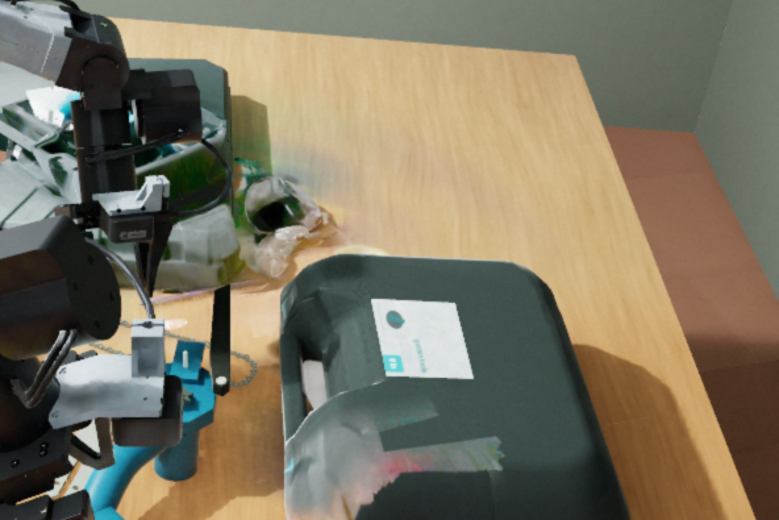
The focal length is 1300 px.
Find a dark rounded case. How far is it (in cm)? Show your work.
Pixel: (440, 446)
Opposite edges: (283, 425), (599, 425)
Apparent size = 599 - 283 = 316 px
Actual size: about 30.3 cm
Distance from the camera = focal length * actual size / apparent size = 1300 * 30.3 / 316 = 124.7 cm
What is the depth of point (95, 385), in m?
0.792
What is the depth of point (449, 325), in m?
1.319
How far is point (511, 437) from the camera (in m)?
1.193
